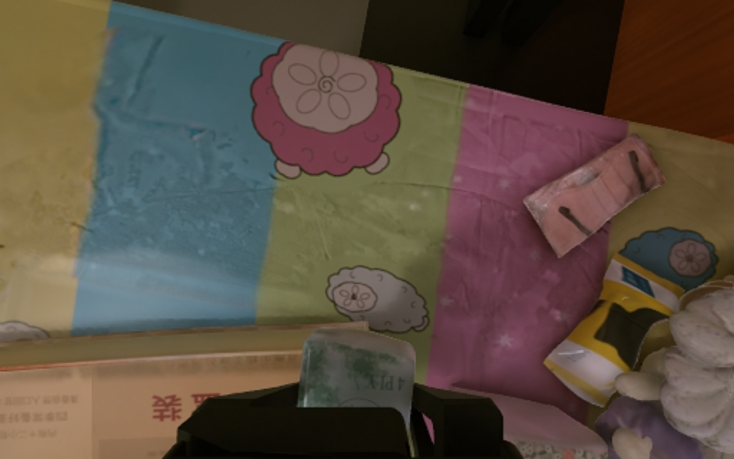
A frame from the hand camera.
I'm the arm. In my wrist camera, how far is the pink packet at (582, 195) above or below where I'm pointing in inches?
4.6 in up
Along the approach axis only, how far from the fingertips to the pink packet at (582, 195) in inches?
About 2.1 in
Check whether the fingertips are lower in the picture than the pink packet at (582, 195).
Yes
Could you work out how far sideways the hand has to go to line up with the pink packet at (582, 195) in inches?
6.4 in to the right
